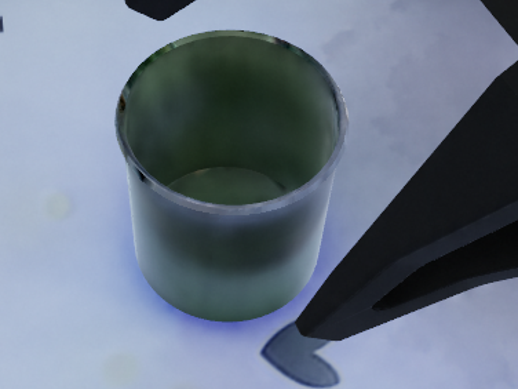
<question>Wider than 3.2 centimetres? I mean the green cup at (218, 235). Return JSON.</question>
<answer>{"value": true}</answer>
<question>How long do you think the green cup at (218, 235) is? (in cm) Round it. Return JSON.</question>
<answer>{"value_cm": 10}</answer>
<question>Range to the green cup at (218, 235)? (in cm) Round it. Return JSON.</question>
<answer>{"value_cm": 33}</answer>
